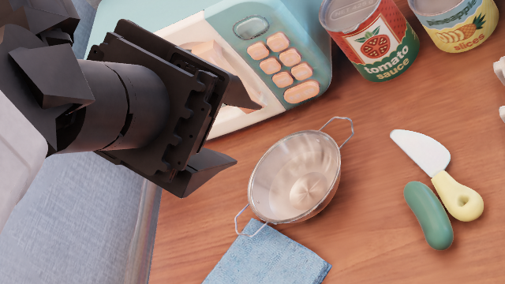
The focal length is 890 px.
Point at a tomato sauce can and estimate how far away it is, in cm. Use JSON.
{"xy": [402, 39], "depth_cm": 81.9}
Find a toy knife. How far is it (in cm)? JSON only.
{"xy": [419, 144], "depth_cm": 77.5}
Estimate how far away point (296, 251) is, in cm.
78.0
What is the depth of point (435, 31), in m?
0.797
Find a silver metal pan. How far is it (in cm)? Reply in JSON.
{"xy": [310, 179], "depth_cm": 82.9}
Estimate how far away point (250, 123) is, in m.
0.912
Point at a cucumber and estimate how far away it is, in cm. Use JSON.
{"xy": [428, 215], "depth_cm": 70.5}
